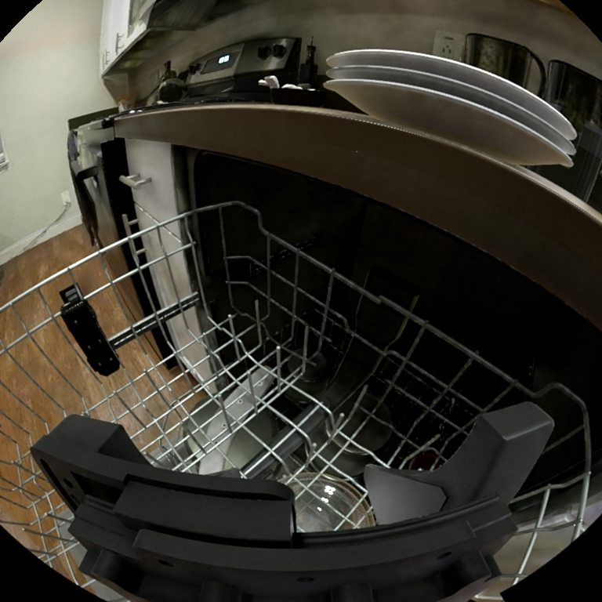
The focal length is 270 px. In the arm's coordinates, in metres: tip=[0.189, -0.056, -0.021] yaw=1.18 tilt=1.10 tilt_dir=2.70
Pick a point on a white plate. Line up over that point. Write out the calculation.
White plate: at (371, 94)
Spot straight below the gripper: (301, 476)
Gap right in the picture ≈ 0.027 m
Gap up in the picture ≈ 0.130 m
Picture right, in the arm's axes = (cos(yaw), sin(yaw)) = (cos(1.18), sin(1.18)) = (0.381, 0.925)
Picture up, in the arm's axes = (-sin(yaw), cos(yaw)) = (-0.925, 0.381)
Move = gap right × picture right + gap up × picture up = 0.027 × (0.381, 0.925) + 0.130 × (-0.925, 0.381) = (-0.110, 0.075) m
Target = tip + move = (0.189, -0.056) + (-0.110, 0.075) = (0.079, 0.019) m
Distance to move = √((-0.110)² + 0.075²) = 0.133 m
Lined up already (within 0.02 m)? 0.133 ≥ 0.02, so no
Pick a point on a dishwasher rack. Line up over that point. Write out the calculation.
Dishwasher rack: at (379, 312)
Spot straight below the gripper: (301, 476)
Gap right in the picture ≈ 0.094 m
Gap up in the picture ≈ 0.173 m
Picture right, in the arm's axes = (cos(yaw), sin(yaw)) = (cos(1.18), sin(1.18)) = (0.381, 0.925)
Picture up, in the arm's axes = (-sin(yaw), cos(yaw)) = (-0.925, 0.381)
Move = gap right × picture right + gap up × picture up = 0.094 × (0.381, 0.925) + 0.173 × (-0.925, 0.381) = (-0.124, 0.153) m
Target = tip + move = (0.189, -0.056) + (-0.124, 0.153) = (0.065, 0.097) m
Distance to move = √((-0.124)² + 0.153²) = 0.197 m
Lined up already (within 0.02 m)? 0.197 ≥ 0.02, so no
